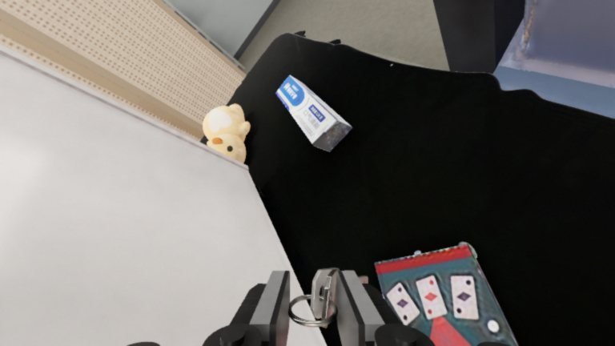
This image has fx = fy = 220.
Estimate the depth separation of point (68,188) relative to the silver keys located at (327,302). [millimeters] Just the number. 75
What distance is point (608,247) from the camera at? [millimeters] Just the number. 172
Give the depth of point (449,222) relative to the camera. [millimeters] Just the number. 244
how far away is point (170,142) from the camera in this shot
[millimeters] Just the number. 311
